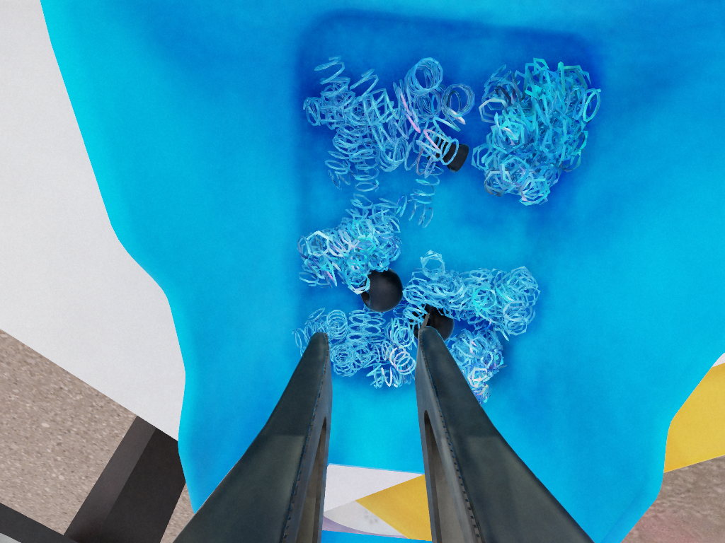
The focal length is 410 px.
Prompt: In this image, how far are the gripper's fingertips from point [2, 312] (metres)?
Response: I'd put it at 0.161m.

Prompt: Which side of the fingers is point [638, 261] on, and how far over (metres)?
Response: Should be 0.061m to the right.

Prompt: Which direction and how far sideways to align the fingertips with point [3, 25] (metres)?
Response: For point [3, 25]: 0.100m to the left.

